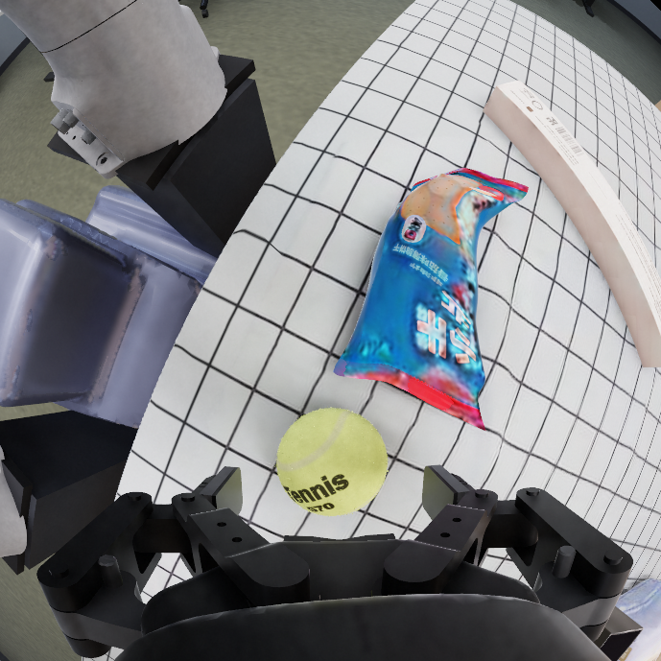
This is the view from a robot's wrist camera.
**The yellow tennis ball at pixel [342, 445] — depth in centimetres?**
16cm.

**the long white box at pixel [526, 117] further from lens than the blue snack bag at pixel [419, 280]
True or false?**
True.

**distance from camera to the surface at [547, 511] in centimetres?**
7cm.

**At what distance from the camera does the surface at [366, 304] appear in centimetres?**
20cm.

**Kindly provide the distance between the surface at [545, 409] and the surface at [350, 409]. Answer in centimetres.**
17cm.

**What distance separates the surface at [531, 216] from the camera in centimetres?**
24cm.

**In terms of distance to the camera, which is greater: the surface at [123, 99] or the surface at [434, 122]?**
The surface at [434, 122].

